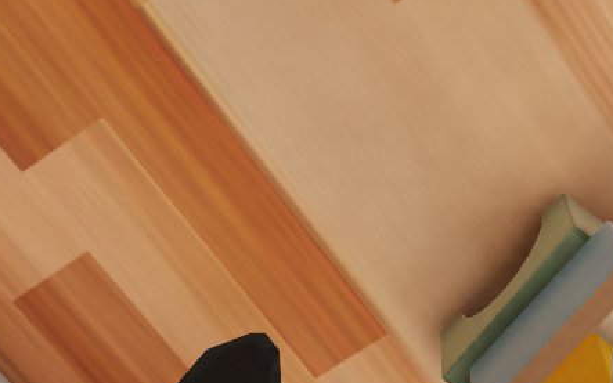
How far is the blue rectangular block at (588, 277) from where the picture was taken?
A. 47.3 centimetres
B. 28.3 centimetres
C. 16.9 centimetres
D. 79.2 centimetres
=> B
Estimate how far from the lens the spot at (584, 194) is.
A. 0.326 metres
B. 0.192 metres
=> A
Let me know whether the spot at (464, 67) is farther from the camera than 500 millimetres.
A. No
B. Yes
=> A
